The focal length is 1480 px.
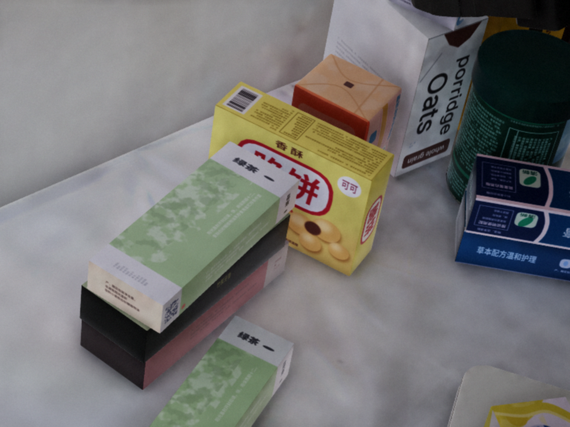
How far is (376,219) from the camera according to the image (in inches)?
50.63

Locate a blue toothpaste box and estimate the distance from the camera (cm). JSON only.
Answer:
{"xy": [526, 201], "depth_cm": 126.8}

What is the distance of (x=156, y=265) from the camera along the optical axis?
1.123m

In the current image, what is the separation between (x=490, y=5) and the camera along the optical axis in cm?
123.4

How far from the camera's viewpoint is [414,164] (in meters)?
1.400

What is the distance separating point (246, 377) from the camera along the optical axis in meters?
1.142

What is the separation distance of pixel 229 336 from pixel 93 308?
4.35 inches

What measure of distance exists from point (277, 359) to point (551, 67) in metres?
0.372

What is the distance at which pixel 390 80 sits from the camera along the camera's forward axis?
1.346 meters

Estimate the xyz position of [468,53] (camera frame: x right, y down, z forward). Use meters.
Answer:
(0.166, -0.145, 1.333)

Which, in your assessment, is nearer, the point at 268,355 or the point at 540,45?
the point at 268,355

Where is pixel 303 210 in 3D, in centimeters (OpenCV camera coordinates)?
(1.6, -0.2, 127.4)

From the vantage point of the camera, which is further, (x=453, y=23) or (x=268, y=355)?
(x=453, y=23)

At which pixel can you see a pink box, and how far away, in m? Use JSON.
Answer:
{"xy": [125, 368], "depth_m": 1.169}

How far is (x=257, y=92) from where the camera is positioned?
4.188ft

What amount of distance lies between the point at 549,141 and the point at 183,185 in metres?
0.337

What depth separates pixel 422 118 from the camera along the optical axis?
4.452ft

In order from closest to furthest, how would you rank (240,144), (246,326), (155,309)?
(155,309) < (246,326) < (240,144)

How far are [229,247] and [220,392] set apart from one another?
0.371ft

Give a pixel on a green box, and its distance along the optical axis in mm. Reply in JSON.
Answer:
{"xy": [159, 241], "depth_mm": 1142}
